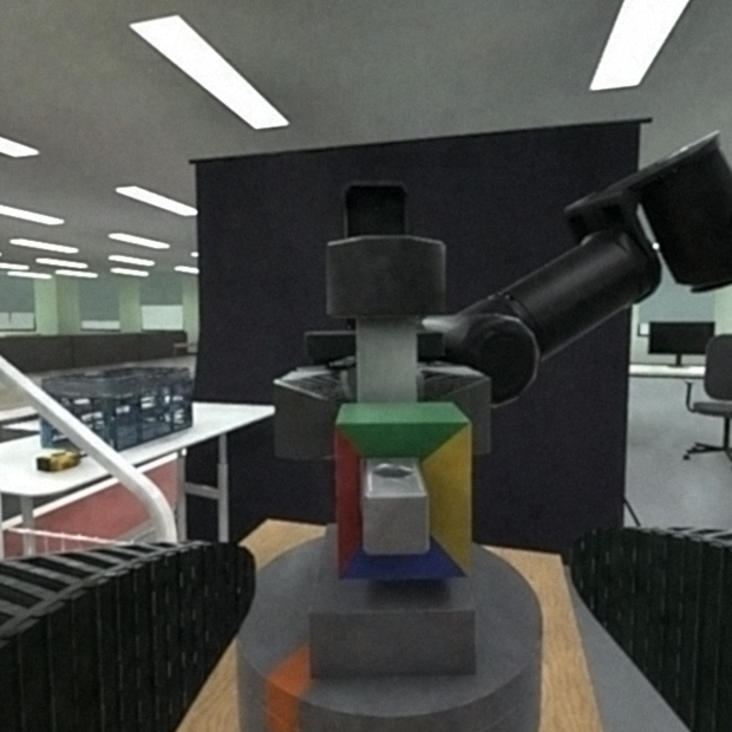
What's nearer the camera in this picture, point (585,718) or the dark blue basket located at (103,380)? Answer: Of point (585,718) and the dark blue basket located at (103,380), the shallower in depth is point (585,718).
How far is point (538,283) to the dark blue basket located at (103,380)? I need it in cm. Answer: The actual distance between point (538,283) and the dark blue basket located at (103,380) is close to 153.6 cm.
Give me the depth of point (377,592). I need it in cm. Answer: In camera coordinates, point (377,592) has a depth of 11.4 cm.
For this photo, is point (538,283) or point (103,471) closer to the camera? Answer: Between point (103,471) and point (538,283), the nearer to the camera turns out to be point (538,283).
